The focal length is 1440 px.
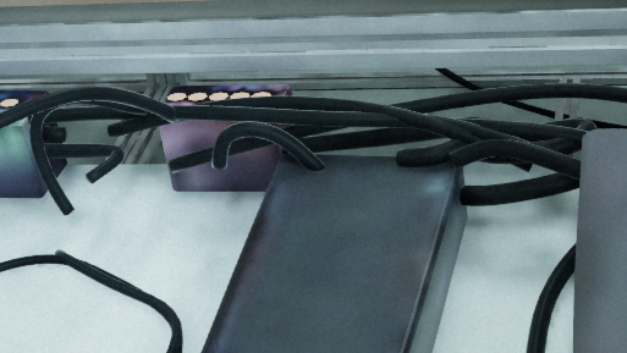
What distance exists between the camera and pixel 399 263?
0.581 metres

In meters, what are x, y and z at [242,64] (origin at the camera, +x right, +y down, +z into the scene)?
(-0.036, -0.057, 0.728)

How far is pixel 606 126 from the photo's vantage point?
1.881 metres

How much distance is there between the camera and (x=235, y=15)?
0.713 metres

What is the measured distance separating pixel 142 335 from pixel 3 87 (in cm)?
165.4

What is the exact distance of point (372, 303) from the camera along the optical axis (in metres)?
0.561

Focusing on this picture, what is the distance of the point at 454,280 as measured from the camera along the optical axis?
0.622 m

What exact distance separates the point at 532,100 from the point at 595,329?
152.4 centimetres

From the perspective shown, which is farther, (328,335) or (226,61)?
(226,61)

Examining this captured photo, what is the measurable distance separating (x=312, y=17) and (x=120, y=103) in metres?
0.115

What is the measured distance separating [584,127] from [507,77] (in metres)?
1.409

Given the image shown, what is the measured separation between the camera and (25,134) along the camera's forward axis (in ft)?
2.307

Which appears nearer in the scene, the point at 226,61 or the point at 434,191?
the point at 434,191

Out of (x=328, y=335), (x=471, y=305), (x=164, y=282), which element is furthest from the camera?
(x=164, y=282)

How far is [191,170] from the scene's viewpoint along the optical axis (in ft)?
2.301

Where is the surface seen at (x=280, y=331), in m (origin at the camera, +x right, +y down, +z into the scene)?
(-0.013, 0.060, 0.553)

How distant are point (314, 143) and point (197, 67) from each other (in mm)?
88

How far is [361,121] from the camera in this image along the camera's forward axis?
64.6 cm

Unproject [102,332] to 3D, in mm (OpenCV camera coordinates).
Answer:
(-91, 68, 623)

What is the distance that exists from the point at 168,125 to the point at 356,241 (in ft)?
0.449

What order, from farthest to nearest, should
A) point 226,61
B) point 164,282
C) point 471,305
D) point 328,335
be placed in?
1. point 226,61
2. point 164,282
3. point 471,305
4. point 328,335

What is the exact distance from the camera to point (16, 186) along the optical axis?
72.1 centimetres
